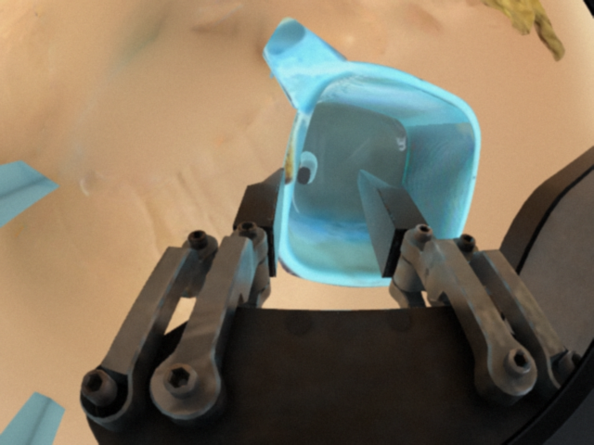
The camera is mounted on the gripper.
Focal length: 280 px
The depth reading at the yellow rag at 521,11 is 24.3 centimetres.
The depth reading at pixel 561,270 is 21.4 centimetres.
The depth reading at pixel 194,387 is 3.1 centimetres.
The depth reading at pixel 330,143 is 23.5 centimetres.
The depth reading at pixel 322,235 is 23.9 centimetres.
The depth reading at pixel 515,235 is 28.9 centimetres.
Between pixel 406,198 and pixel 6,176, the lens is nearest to pixel 406,198.
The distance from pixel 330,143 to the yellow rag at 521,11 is 40.1 centimetres.
